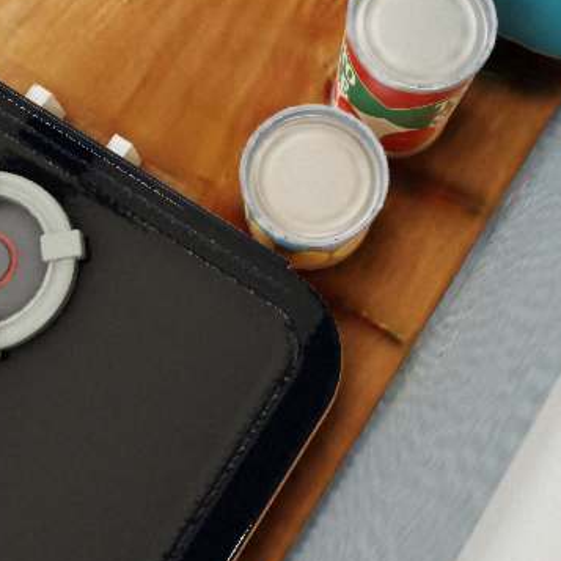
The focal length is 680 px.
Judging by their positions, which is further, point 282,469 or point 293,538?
point 293,538

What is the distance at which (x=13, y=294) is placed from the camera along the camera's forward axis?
31.7 cm

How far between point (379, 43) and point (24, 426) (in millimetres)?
234

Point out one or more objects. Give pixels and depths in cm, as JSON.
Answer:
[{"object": "tomato sauce can", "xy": [426, 63], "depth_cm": 30.0}, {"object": "pineapple can", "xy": [315, 181], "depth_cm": 32.1}]

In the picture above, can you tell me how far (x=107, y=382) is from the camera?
0.311m

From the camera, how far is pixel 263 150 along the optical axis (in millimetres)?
323

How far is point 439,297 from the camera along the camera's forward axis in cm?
36.5

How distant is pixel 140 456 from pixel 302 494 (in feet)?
0.290

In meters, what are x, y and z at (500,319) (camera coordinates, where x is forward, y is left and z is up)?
(0.220, -0.071, -0.013)

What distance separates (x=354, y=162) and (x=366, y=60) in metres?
0.047

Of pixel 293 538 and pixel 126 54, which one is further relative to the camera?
pixel 126 54

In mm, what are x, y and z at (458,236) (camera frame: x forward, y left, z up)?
(368, -96, 24)

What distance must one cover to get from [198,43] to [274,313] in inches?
6.74

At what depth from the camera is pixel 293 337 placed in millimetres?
313

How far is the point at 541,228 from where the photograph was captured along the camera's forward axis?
0.243m

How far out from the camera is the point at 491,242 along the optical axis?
329 mm

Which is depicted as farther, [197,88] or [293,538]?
[197,88]

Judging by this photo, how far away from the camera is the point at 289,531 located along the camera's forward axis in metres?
0.341
